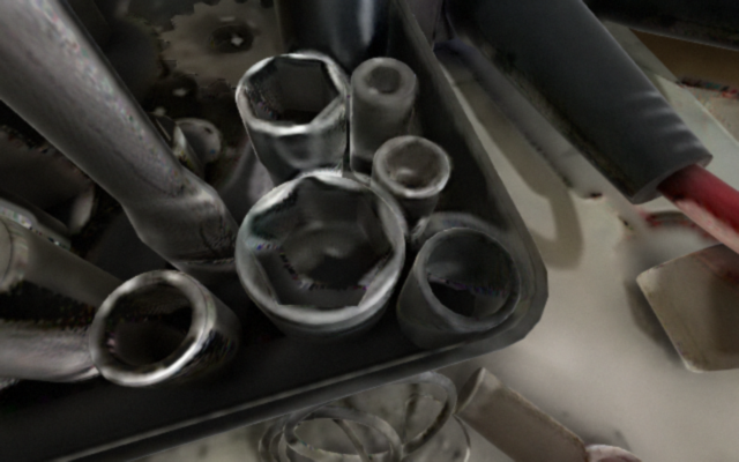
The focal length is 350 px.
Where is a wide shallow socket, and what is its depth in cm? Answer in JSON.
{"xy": [321, 228], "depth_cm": 9.2}
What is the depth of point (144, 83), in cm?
12.3
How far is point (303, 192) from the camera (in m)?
0.08
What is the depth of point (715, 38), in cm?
10.6
